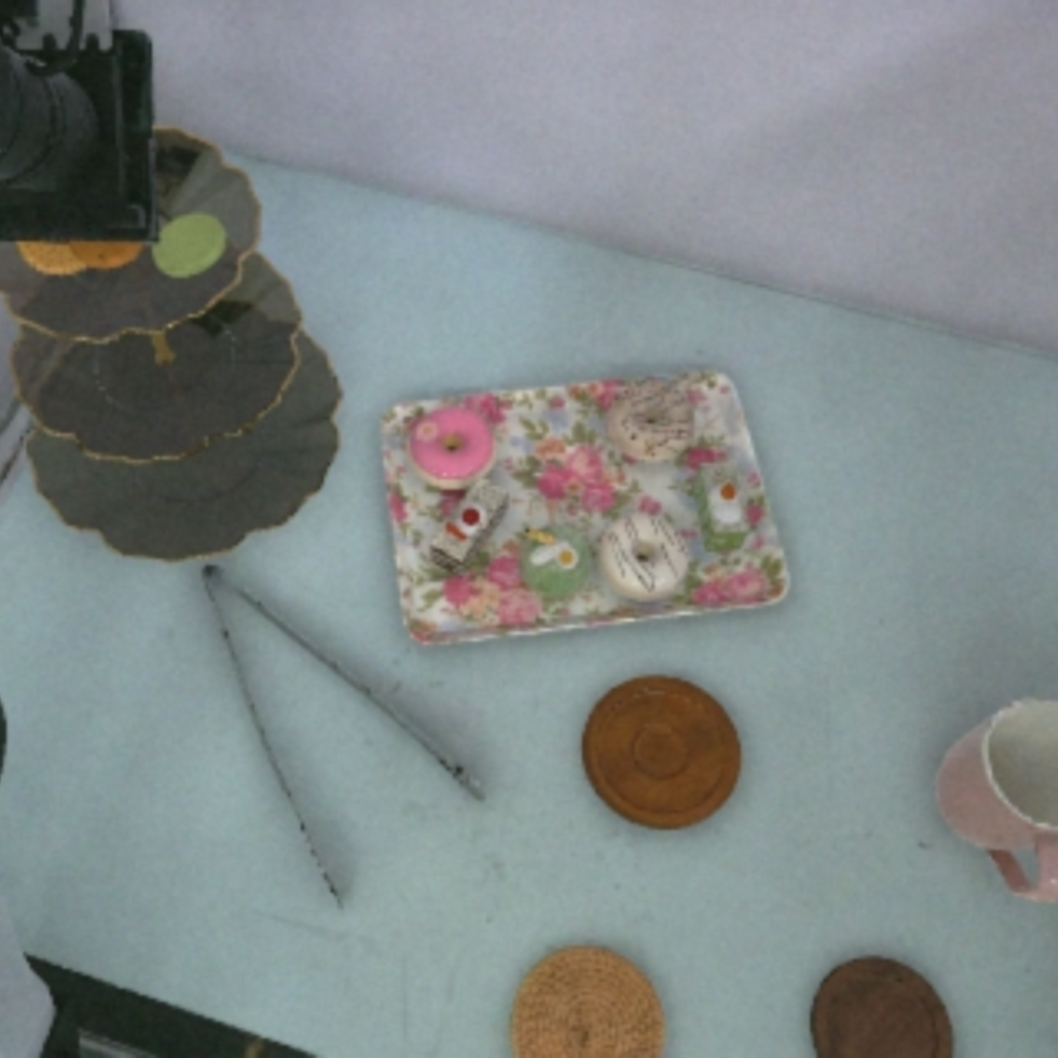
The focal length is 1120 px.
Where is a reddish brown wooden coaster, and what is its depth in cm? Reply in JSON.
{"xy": [639, 742], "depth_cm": 81.7}
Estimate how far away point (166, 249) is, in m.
0.70
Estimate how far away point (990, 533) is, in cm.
90.2
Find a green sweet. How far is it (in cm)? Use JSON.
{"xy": [553, 557], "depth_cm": 84.4}
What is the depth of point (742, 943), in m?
0.76
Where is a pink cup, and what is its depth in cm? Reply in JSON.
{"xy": [1049, 778], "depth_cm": 77.0}
